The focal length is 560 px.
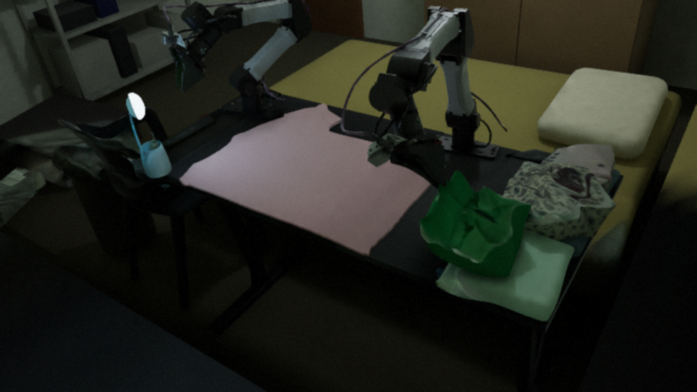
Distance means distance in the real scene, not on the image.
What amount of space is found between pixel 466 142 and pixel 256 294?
3.570ft

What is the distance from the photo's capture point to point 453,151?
5.261 ft

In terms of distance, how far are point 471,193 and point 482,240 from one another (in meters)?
0.124

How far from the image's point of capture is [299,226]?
1383mm

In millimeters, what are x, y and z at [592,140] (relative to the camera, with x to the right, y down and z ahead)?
(894, -205, 2067)

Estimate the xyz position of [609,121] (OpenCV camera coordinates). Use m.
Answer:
(0.976, -0.280, 2.109)

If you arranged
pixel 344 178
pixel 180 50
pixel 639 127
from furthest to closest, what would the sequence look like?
pixel 639 127
pixel 180 50
pixel 344 178

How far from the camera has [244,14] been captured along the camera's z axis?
1.713m

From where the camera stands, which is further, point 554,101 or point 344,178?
point 554,101

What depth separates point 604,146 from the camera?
4.633ft

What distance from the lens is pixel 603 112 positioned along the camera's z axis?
7.096ft

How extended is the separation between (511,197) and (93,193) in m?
1.742

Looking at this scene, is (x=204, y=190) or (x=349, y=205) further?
(x=204, y=190)

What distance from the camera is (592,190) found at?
1.197 metres

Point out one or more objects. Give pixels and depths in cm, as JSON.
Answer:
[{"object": "pillow", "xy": [592, 112], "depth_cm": 217.6}, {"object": "glowing lamp", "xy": [161, 164], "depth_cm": 161.4}, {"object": "mint folded cloth", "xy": [541, 279], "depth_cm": 107.9}, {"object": "crumpled green cloth", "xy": [467, 227], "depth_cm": 110.9}]

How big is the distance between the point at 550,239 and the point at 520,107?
1.407 metres

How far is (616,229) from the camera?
175.4 centimetres

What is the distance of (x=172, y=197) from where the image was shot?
2140mm
